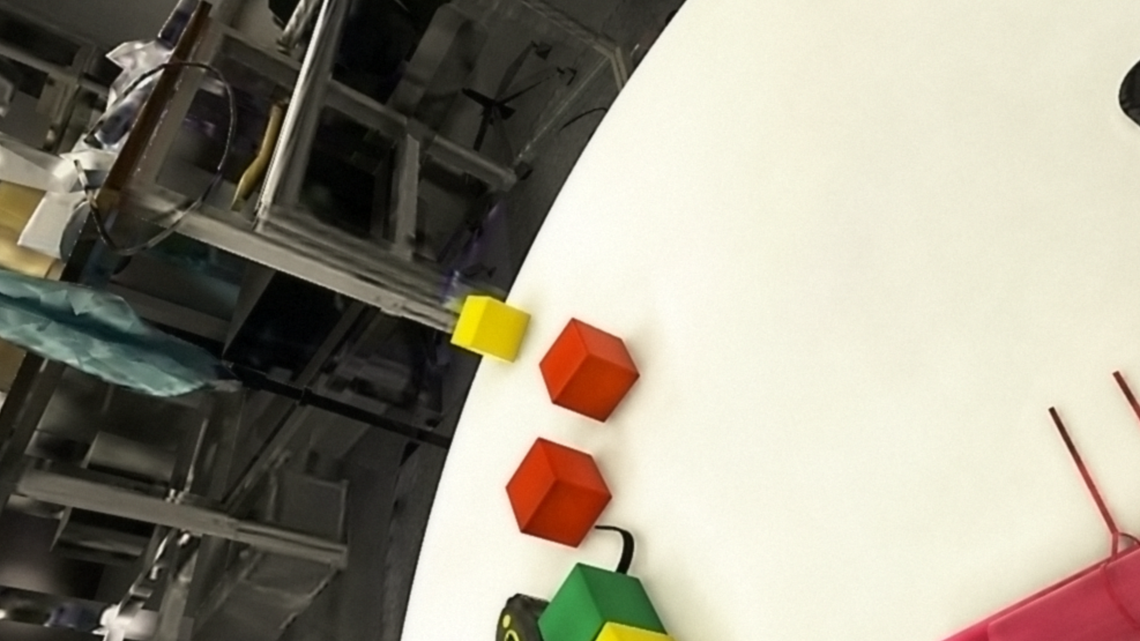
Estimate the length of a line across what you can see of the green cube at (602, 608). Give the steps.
Actual size ≈ 6.8 cm
Edges: (544, 640), (643, 587)
Size in pixels = √((643 − 544)² + (640 − 587)²) = 112 px
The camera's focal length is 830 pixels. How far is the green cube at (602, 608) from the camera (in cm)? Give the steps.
Depth = focal length × actual size / size in pixels = 830 × 6.8 / 112 = 50.4 cm
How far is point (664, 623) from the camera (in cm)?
49.3
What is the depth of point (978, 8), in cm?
47.8
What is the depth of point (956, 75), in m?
0.472
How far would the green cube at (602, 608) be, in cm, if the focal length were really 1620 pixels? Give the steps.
Depth = focal length × actual size / size in pixels = 1620 × 6.8 / 112 = 98.4 cm
